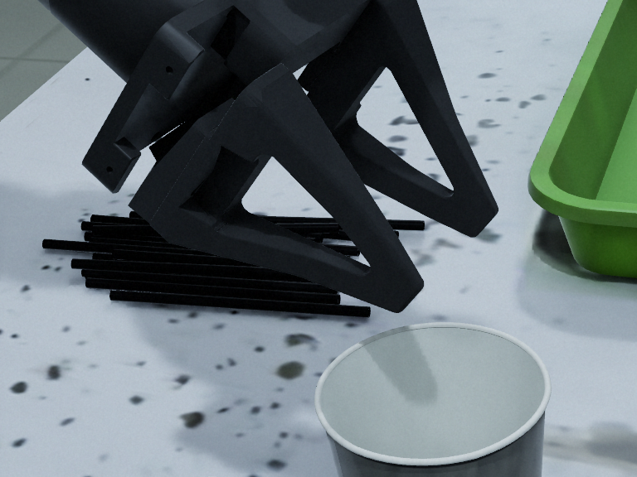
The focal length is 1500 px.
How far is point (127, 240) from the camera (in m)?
0.71
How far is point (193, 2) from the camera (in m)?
0.45
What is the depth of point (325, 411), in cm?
45.3
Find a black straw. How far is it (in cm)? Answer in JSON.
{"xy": [235, 304], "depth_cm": 65.8}
